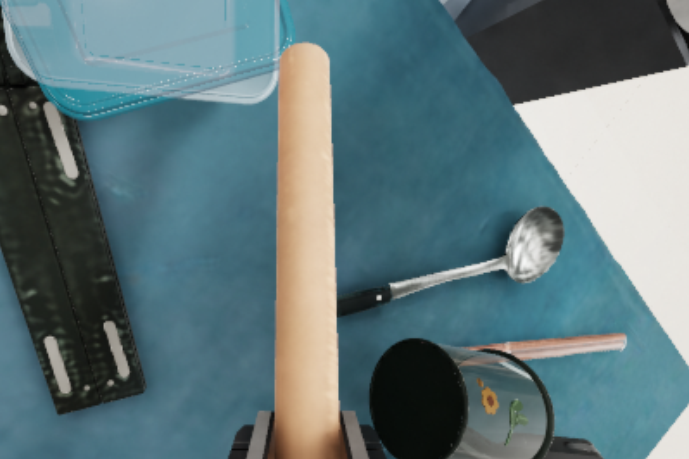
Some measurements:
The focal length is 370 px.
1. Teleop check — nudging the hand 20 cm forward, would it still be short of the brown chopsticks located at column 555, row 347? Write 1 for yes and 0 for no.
1
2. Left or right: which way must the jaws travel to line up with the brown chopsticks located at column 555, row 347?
I'm going with right.
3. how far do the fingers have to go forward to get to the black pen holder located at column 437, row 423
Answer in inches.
That'd be 3.5 in.
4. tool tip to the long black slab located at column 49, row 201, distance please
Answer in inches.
8.8 in, roughly.
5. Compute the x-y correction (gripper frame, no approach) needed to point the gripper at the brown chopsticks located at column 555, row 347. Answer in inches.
The sideways and vertical offset from the gripper's axis to the brown chopsticks located at column 555, row 347 is 11.2 in to the right and 2.4 in down.
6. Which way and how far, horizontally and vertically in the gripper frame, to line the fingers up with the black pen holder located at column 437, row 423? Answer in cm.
It's 8.5 cm to the right and 4.5 cm down in the gripper's frame.
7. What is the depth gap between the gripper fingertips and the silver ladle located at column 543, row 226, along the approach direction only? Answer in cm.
23.6 cm more.
